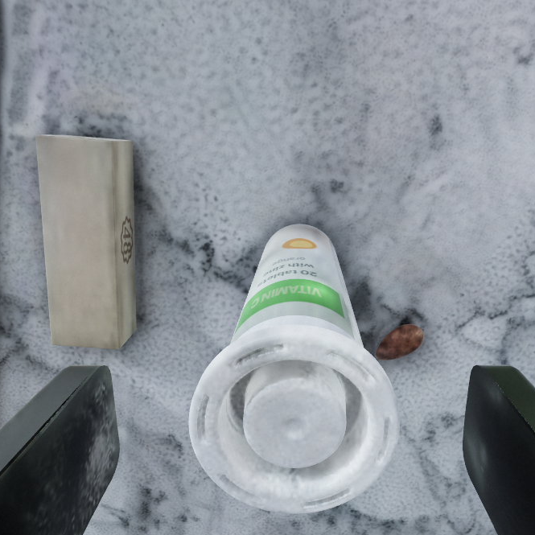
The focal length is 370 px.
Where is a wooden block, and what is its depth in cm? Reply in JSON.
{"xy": [104, 179], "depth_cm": 12.1}
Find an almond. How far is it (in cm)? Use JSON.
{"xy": [403, 341], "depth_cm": 14.2}
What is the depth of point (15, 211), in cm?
13.9
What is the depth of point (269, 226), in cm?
14.0
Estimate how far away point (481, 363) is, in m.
0.154
